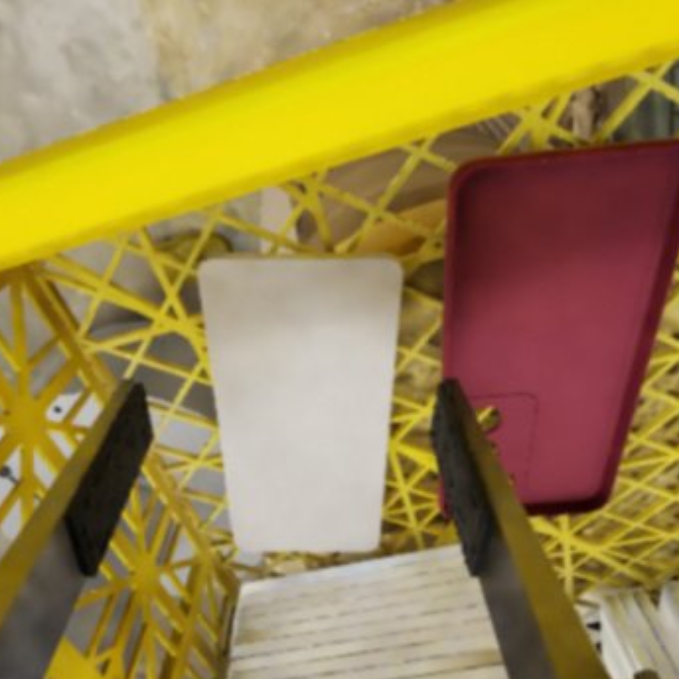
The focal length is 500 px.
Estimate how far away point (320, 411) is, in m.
0.21
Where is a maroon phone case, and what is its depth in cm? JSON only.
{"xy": [516, 265], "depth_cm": 18.1}
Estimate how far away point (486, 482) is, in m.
0.12
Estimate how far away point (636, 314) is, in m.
0.19
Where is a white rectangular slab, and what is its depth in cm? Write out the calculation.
Location: (308, 427)
Opposite edges: (215, 402), (390, 402)
Span in pixels = 390 - 215 = 175 px
Physical span: about 7.2 cm
Distance = focal length * physical span / span in pixels = 500 * 7.2 / 175 = 20.6 cm
